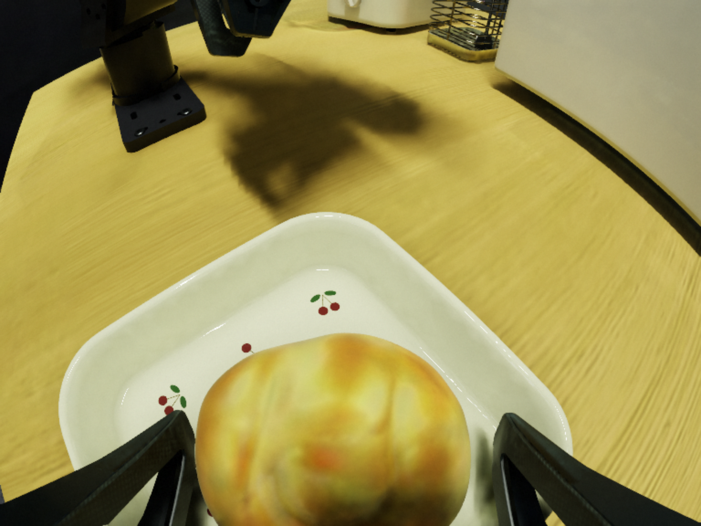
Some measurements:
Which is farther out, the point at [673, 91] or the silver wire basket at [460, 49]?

The silver wire basket at [460, 49]

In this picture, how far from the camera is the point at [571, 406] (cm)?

12.3 centimeters

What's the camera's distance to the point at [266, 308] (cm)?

14.7 centimeters

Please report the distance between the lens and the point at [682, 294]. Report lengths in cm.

15.8 centimeters

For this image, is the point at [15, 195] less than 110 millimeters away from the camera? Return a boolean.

False

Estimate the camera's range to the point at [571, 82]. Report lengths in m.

0.218 meters

